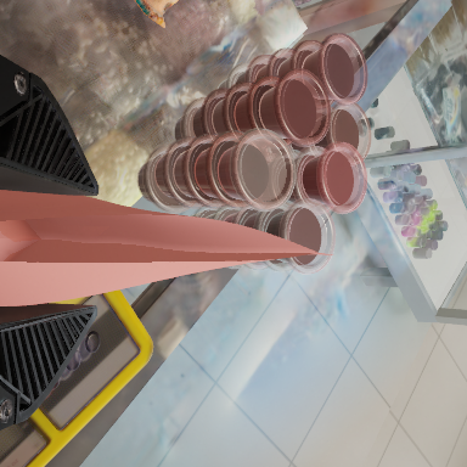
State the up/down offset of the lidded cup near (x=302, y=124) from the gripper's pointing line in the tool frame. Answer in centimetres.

up 8.1 cm

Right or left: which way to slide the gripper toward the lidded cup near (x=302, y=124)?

right

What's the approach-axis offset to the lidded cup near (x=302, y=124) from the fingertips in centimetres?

about 18.9 cm

